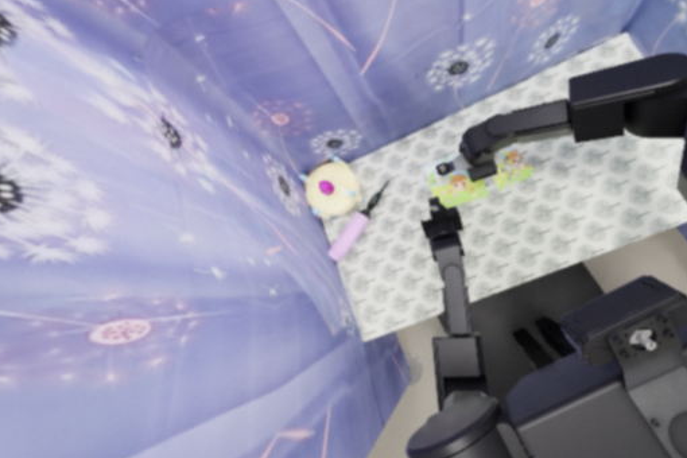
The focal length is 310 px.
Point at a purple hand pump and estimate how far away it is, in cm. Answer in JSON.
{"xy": [360, 222], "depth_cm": 90.4}
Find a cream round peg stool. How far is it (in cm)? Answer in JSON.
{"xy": [344, 194], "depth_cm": 91.5}
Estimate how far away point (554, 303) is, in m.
1.21
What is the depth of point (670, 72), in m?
0.48
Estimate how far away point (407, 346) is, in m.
1.54
